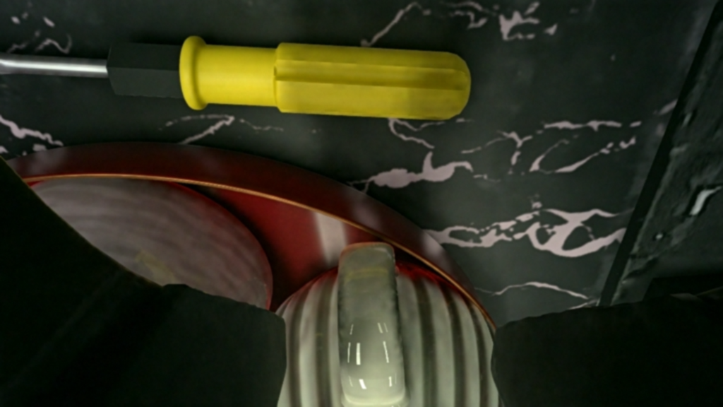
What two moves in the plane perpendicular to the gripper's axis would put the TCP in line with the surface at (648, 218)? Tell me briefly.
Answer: Move 112 mm right and 18 mm down.
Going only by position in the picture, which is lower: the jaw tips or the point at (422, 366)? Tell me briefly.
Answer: In the picture, the point at (422, 366) appears lower than the jaw tips.
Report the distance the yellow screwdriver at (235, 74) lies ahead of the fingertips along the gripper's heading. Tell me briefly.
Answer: About 43 mm, forward only.
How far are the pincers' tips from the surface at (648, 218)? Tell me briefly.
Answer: Looks like 141 mm.
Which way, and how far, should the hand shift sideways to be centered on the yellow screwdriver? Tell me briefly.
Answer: Maybe 41 mm left.
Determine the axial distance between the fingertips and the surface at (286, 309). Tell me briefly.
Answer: The surface at (286, 309): 52 mm.
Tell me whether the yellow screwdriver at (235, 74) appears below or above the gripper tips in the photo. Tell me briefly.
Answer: The yellow screwdriver at (235, 74) appears above the gripper tips in the photo.
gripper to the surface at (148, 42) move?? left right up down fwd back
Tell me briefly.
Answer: It's 69 mm left, 54 mm up and 57 mm forward.
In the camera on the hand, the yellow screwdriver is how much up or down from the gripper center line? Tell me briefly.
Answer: Just 47 mm up.
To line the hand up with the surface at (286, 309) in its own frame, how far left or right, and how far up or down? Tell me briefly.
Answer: Move 34 mm left and 40 mm down.
